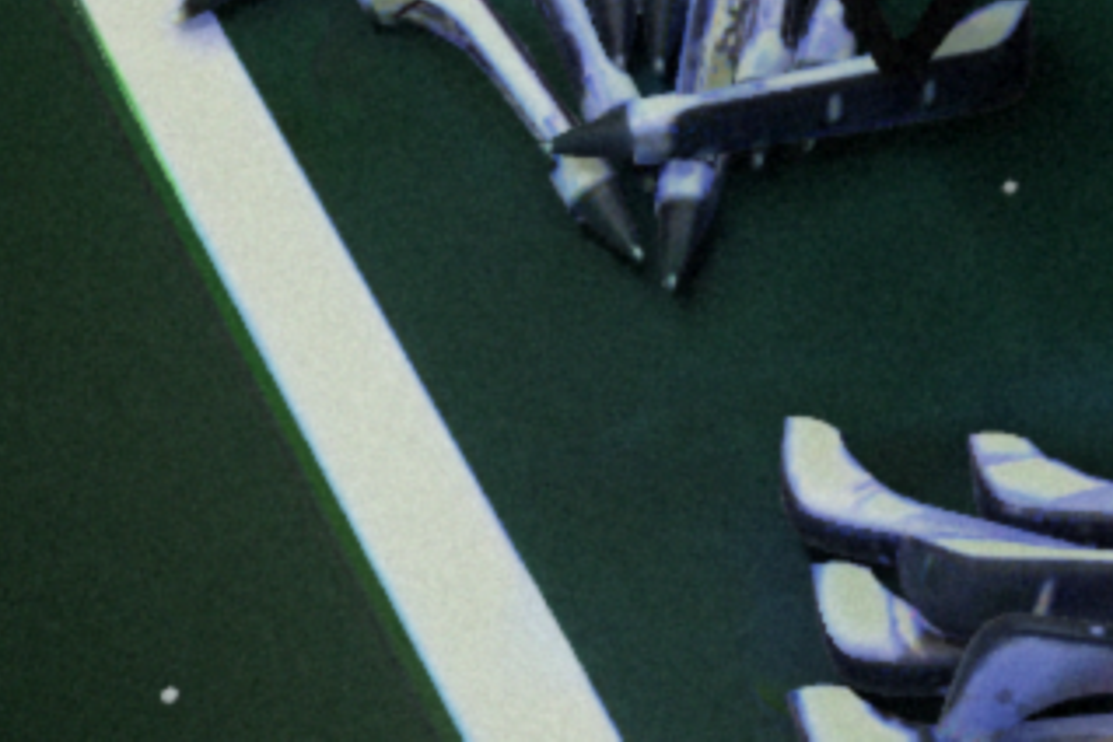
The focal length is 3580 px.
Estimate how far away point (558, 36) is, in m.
1.289
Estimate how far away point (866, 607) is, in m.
1.103
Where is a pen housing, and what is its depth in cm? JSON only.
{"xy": [985, 57], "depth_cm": 123.7}
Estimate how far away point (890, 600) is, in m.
1.104
